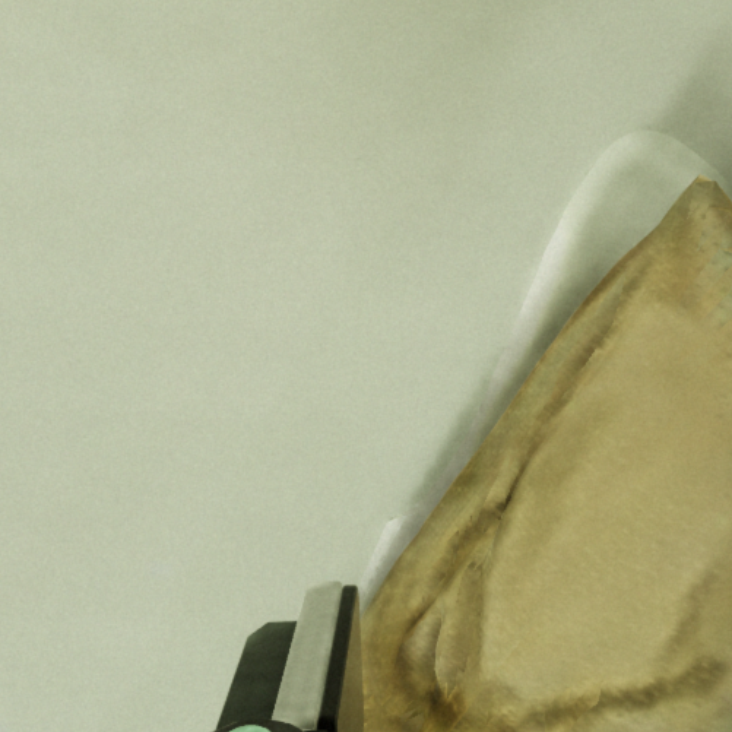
**Question:** The spot at pixel (599, 471) is how far from the camera, in metres? Answer in JSON.
**Answer:** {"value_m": 0.220}

**Question:** What is the depth value of the spot at pixel (721, 433), in metres? Answer in JSON.
**Answer:** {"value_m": 0.214}

**Question:** Does the spot at pixel (719, 456) appear closer to the camera than the spot at pixel (434, 687) in this picture? Answer in JSON.
**Answer:** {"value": true}

**Question:** 0.3 m — is the spot at pixel (536, 557) closer than that to the camera? Answer in JSON.
**Answer:** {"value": true}

**Question:** What's the range from the camera to the spot at pixel (623, 615), in metres? Answer in JSON.
**Answer:** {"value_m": 0.215}

